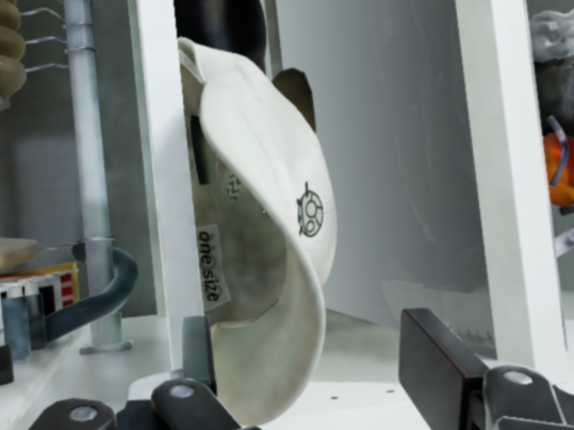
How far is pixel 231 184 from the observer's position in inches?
18.80

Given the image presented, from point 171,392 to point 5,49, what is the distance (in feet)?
1.843

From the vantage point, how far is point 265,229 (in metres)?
0.471

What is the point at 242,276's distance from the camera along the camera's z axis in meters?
0.452

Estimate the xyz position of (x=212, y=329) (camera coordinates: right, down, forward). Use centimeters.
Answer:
(-4.8, 7.1, 39.3)

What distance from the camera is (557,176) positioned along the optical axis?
1.712 feet

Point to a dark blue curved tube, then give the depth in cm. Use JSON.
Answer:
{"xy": [95, 312], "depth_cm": 51.0}

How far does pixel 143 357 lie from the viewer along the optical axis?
544mm

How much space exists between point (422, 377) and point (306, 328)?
0.356 feet

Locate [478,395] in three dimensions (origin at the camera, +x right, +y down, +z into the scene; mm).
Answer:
(37, 36, 136)

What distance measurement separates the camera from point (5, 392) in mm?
322

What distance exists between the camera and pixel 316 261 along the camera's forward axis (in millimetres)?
357

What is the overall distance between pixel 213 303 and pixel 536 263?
0.639 feet

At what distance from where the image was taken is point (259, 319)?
340 mm
